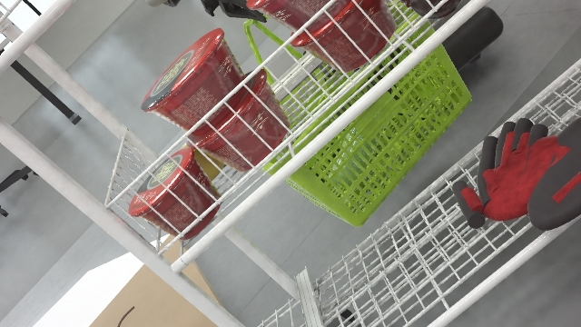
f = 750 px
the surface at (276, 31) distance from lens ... 2.99 m
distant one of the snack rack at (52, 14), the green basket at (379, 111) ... the green basket
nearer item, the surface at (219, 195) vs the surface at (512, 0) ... the surface at (219, 195)
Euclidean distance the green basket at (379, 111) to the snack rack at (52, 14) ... 0.57 m
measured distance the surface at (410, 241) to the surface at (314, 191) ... 0.17 m
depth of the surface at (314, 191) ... 1.11 m
